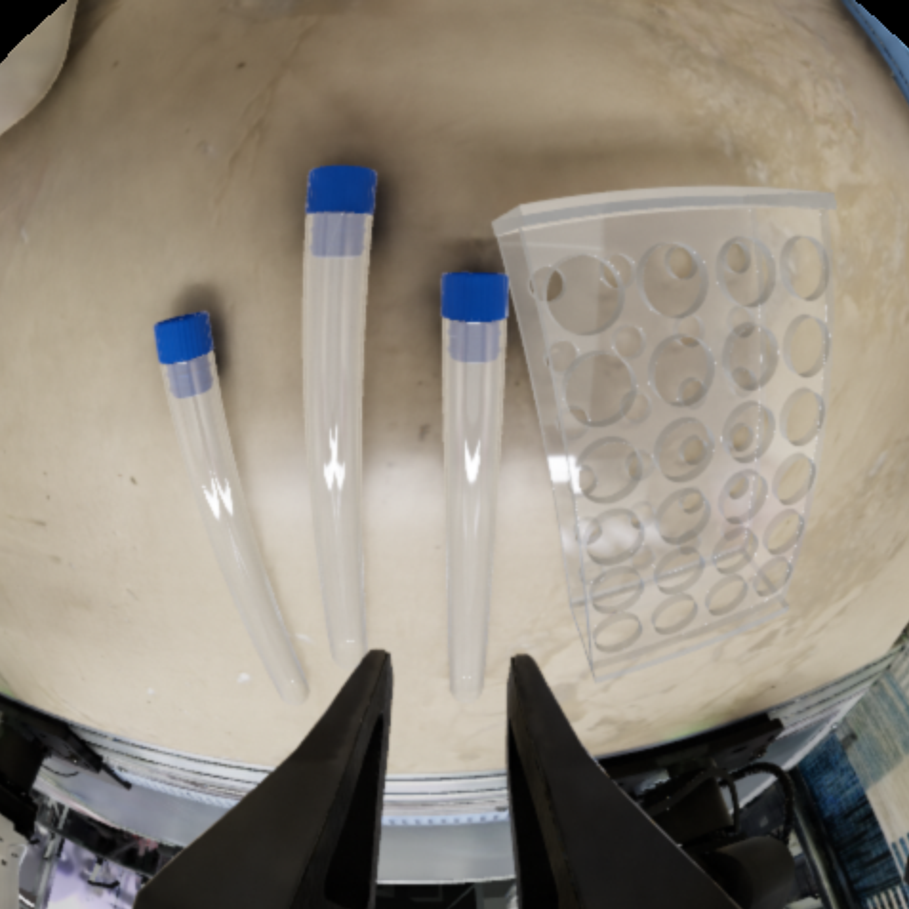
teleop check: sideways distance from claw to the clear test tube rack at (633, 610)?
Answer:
0.051 m to the right
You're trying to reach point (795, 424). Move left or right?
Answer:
right
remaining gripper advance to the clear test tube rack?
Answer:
roughly 0.019 m
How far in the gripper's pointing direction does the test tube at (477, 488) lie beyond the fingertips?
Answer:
roughly 0.035 m
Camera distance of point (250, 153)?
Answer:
roughly 0.076 m
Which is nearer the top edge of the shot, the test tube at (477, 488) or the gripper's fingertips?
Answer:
the test tube at (477, 488)
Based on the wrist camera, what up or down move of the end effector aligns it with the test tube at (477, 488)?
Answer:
0.031 m up
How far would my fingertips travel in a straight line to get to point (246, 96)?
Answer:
roughly 0.154 m
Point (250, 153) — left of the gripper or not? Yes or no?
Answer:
yes
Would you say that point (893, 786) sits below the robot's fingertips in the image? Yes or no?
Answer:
yes
